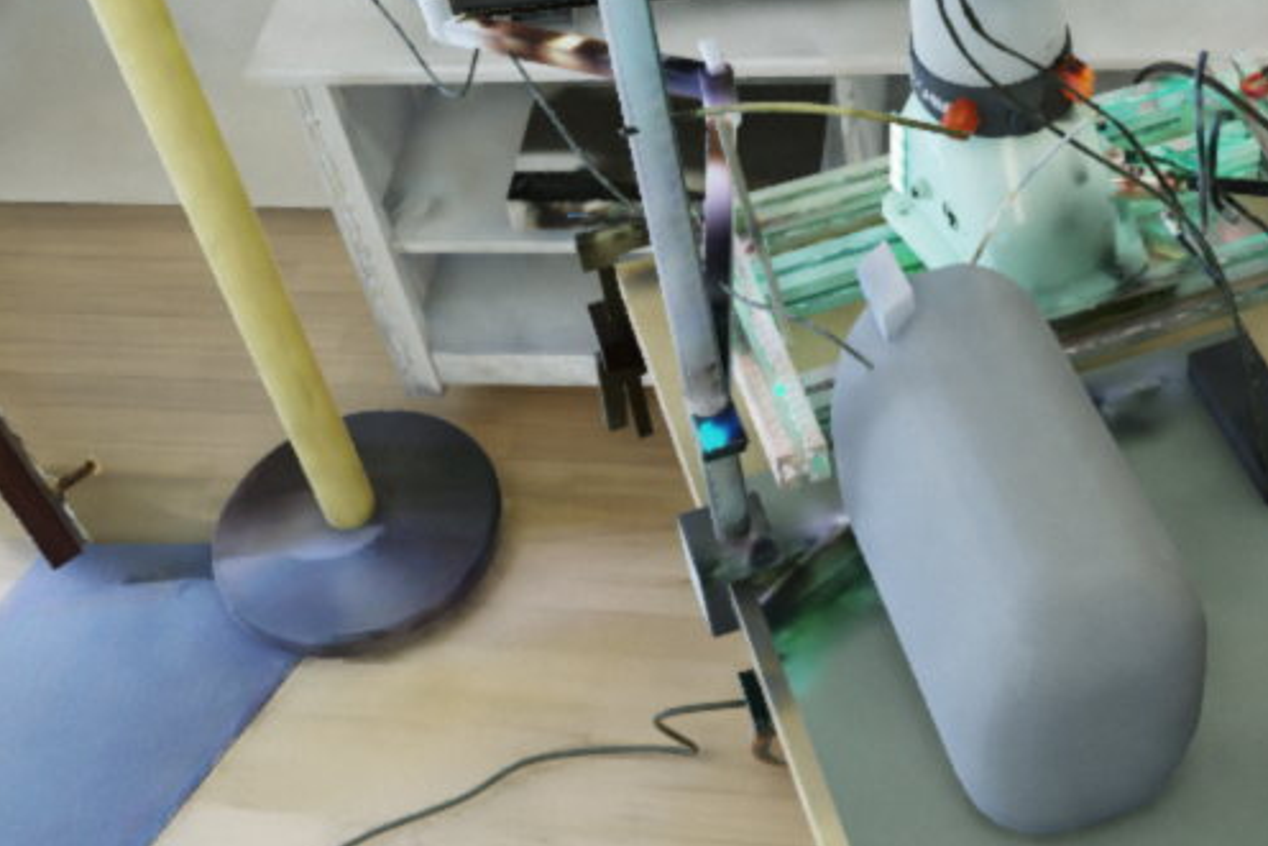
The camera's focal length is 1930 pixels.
> Determine the length of the grey rounded capsule. Give it in centimeters. A rough figure will do. Return JSON.
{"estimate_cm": 35}
> Order the yellow post at <348, 535> and the grey rounded capsule by distance to the camera: which is closest? Return JSON.
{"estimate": "grey rounded capsule"}
